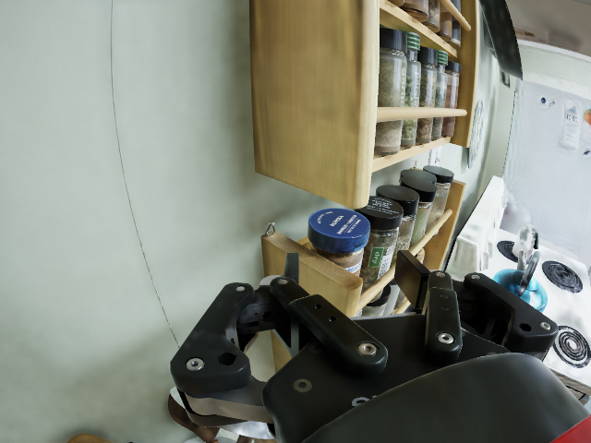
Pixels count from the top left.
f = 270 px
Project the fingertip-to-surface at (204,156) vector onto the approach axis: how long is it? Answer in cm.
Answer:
2.2
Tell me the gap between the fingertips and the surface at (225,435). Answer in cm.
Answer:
35.8
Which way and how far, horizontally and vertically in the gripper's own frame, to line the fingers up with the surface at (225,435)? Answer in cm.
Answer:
left: 13.8 and down: 32.4
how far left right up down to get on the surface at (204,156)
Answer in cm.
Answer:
left: 9.4 and up: 6.7
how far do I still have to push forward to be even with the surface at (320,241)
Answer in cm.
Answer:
3.4
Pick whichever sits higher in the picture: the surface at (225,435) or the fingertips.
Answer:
the fingertips
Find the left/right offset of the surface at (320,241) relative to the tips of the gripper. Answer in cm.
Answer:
left: 1.4
